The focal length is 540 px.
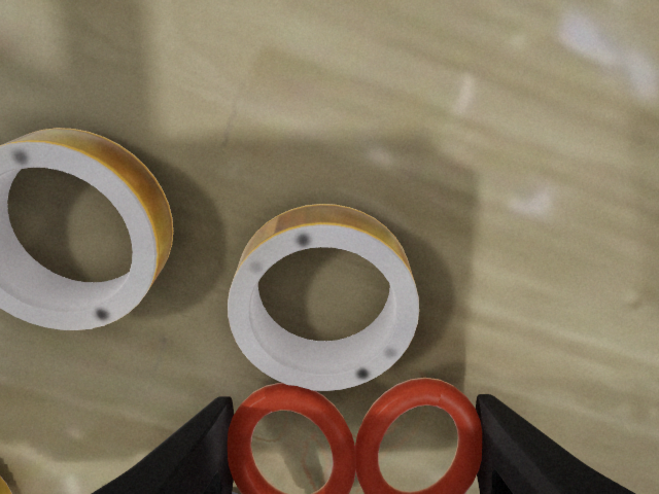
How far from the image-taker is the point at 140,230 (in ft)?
0.305

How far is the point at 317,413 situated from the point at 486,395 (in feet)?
0.110

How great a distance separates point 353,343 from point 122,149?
0.190 ft

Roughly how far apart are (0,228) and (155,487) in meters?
0.059

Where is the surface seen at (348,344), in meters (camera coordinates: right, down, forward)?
(0.004, 0.020, 0.113)

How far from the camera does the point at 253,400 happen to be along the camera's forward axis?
4.12 inches

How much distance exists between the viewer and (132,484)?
7.4 cm

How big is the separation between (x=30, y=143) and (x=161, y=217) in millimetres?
23

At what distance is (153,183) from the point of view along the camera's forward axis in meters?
0.099

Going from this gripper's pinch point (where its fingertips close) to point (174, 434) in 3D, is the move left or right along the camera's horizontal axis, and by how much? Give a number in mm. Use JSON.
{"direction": "left", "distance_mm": 31}

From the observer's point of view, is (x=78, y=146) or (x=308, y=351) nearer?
(x=78, y=146)

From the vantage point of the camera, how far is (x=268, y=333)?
0.353 ft

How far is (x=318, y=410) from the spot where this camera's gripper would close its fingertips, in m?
0.012

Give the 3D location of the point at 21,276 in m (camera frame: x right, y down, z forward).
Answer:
(-0.057, 0.005, 0.103)

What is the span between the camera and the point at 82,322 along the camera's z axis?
0.330ft

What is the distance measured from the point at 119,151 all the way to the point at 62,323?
3.3cm

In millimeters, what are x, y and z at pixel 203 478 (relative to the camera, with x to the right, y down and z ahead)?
(-21, 38, 90)

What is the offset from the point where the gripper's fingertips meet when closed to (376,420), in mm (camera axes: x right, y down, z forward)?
(4, -3, -9)

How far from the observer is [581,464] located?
77 millimetres

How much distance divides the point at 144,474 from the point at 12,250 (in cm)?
5.4

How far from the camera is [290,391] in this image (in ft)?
0.343

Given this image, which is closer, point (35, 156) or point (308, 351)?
point (35, 156)

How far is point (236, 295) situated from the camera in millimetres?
98
